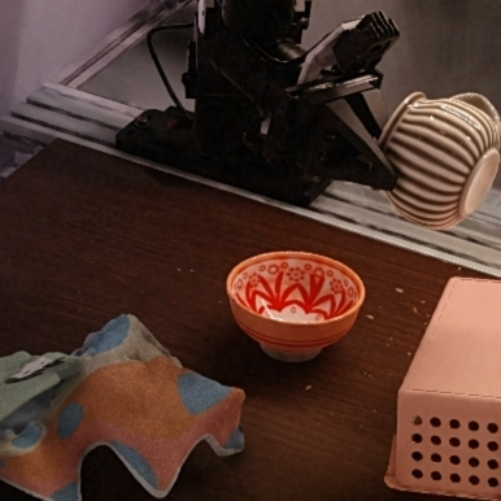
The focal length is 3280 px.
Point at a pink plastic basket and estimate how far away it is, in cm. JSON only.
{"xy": [436, 371], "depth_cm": 254.3}
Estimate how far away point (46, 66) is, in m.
3.15
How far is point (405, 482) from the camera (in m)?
2.55
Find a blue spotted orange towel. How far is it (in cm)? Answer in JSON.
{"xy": [38, 456], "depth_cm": 254.3}
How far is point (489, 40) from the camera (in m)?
3.26
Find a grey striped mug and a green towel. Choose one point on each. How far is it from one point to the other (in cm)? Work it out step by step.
Grey striped mug: at (467, 127), depth ≈ 252.7 cm
Green towel: at (17, 373), depth ≈ 251.9 cm
Gap across the image ≈ 39.4 cm
Depth gap = 252.7 - 251.9 = 0.8 cm
Total distance = sqrt(gap across the image^2 + depth gap^2) = sqrt(39.4^2 + 0.8^2) = 39.4 cm
